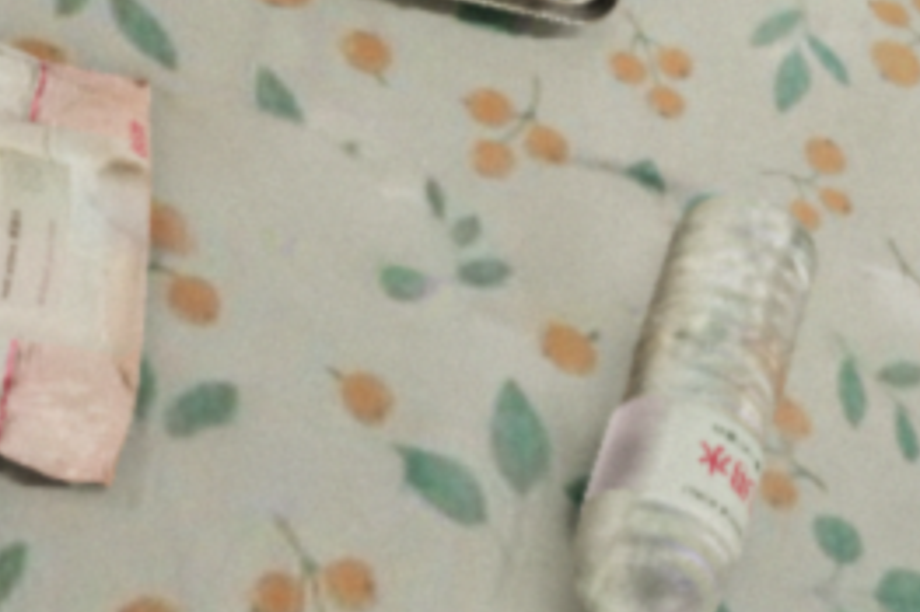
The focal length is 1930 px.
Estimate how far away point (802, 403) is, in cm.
81.6
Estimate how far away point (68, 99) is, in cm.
75.5
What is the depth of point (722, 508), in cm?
70.7
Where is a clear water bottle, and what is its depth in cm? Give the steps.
Location: (645, 568)
Edges: (622, 395), (765, 442)
Size in pixels = √((765 - 622)² + (442 - 395)²) = 151 px
True size ≈ 5.6 cm
Distance from the camera = focal length × true size / size in pixels = 1930 × 5.6 / 151 = 71.6 cm
